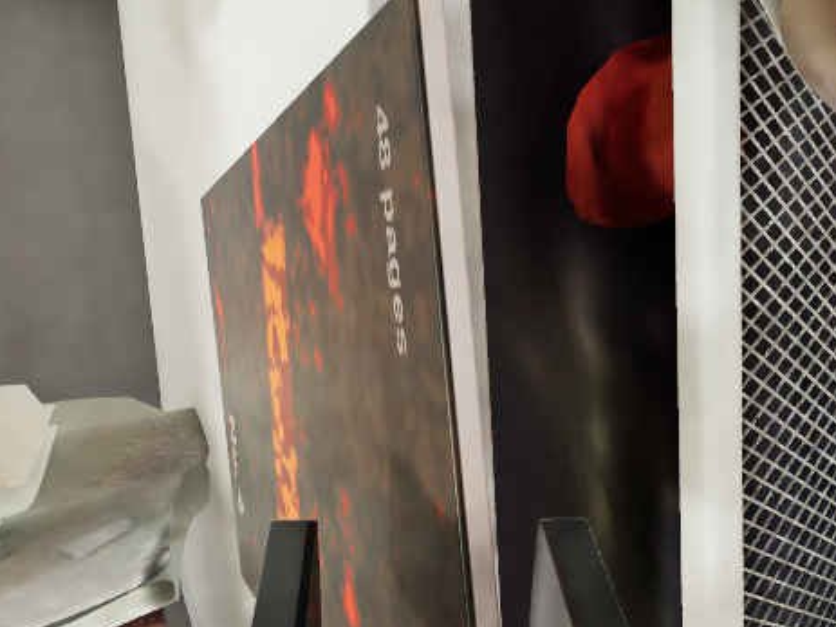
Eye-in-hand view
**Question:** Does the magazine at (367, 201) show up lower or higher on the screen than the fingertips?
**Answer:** The magazine at (367, 201) is higher in the image.

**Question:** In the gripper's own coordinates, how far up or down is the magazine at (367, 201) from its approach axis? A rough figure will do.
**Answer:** The up/down offset of the magazine at (367, 201) from the tool axis, in the gripper's own frame, is 2 inches up.

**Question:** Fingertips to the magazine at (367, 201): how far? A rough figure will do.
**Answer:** I estimate 2 inches.

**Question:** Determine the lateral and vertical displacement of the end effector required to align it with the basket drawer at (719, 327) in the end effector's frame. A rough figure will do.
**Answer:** Move the gripper 2 inches right and 1 inch up.

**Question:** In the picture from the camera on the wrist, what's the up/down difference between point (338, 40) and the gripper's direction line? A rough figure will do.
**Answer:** Point (338, 40) is 3 inches up.

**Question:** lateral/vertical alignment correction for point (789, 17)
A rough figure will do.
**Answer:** Translate 2 inches right and 3 inches up.

